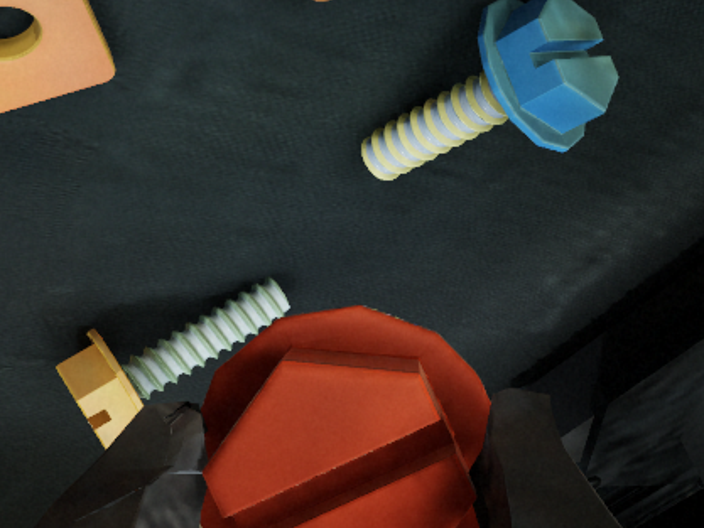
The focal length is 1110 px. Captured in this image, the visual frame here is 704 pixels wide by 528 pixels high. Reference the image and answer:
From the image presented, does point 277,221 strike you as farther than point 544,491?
Yes

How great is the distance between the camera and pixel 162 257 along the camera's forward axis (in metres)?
0.271

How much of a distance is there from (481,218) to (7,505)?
18.1 centimetres

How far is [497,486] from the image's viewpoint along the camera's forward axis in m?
0.103

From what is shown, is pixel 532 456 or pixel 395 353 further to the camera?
pixel 395 353

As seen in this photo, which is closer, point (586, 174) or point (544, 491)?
point (544, 491)

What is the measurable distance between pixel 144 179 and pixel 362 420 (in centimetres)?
14.6

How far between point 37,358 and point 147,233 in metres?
0.056

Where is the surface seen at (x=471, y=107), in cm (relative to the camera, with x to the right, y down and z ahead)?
(2.5, -3.3, 23.0)

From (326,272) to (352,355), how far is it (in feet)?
0.604

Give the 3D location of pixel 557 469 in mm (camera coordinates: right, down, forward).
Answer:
(18, 18, 98)

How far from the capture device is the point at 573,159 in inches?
11.51

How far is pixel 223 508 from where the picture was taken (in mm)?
109

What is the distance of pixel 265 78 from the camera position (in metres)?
0.227

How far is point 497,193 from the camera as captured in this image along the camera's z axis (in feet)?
0.967

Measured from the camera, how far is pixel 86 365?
0.274 meters

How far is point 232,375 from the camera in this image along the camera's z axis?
0.393 feet
